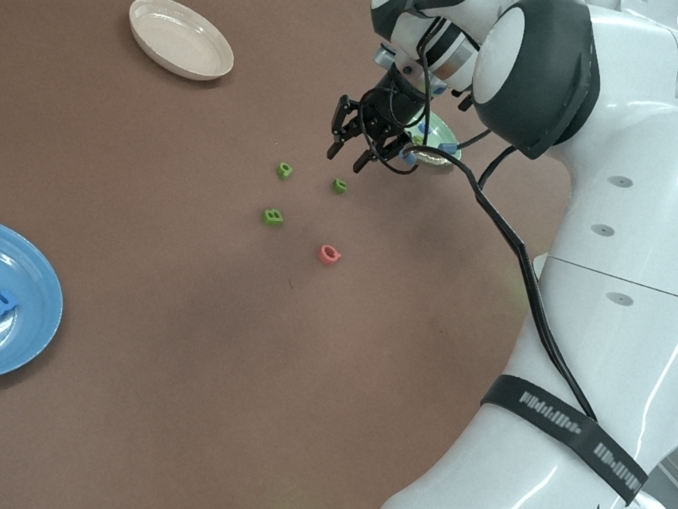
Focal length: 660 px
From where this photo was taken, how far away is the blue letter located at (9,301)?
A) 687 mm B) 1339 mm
A

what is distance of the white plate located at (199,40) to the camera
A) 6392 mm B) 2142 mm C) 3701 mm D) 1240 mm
D

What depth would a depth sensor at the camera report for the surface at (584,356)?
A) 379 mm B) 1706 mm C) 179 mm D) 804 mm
A

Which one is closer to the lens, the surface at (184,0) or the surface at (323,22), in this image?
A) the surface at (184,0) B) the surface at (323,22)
A

